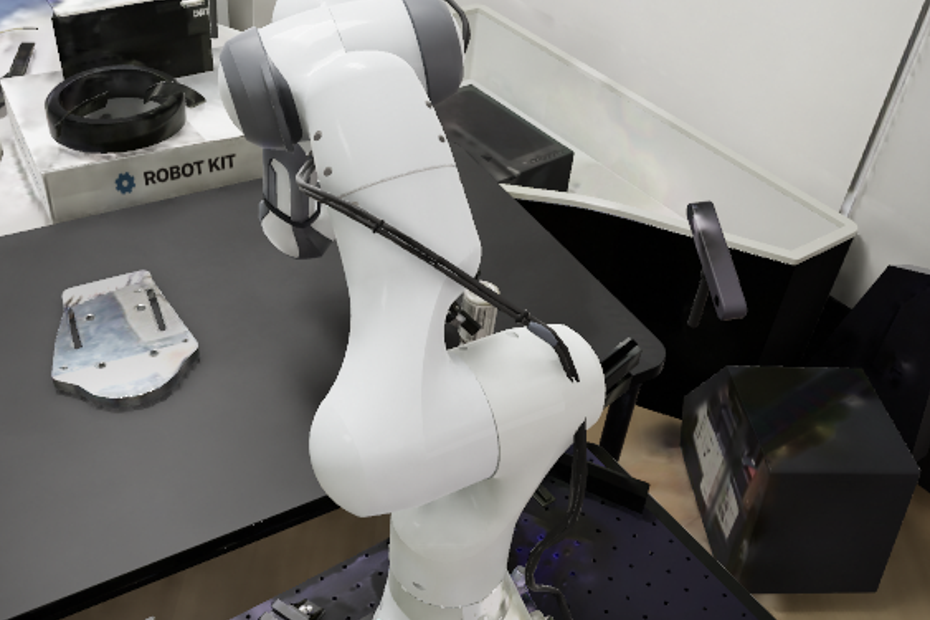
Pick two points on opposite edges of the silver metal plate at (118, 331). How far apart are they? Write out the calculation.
True span ~ 17.5 cm
Edges: (53, 359), (184, 326)
Apparent span = sqrt((184 - 53)**2 + (359 - 326)**2) = 135 px
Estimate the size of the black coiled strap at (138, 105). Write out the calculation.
True span ~ 26.7 cm
Edges: (46, 117), (204, 98)
Apparent span = sqrt((204 - 46)**2 + (117 - 98)**2) = 159 px
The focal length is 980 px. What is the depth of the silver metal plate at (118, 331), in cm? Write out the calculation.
Distance from the camera = focal length * true span / apparent span = 980 * 17.5 / 135 = 127.0 cm
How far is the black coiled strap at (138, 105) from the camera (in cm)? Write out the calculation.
Distance from the camera = focal length * true span / apparent span = 980 * 26.7 / 159 = 164.6 cm
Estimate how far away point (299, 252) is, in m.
1.21
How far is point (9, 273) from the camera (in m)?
1.45
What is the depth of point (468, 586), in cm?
86.3
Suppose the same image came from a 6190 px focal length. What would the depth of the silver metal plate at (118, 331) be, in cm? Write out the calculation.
Distance from the camera = focal length * true span / apparent span = 6190 * 17.5 / 135 = 802.4 cm
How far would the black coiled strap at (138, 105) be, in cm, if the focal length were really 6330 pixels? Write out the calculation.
Distance from the camera = focal length * true span / apparent span = 6330 * 26.7 / 159 = 1063.0 cm
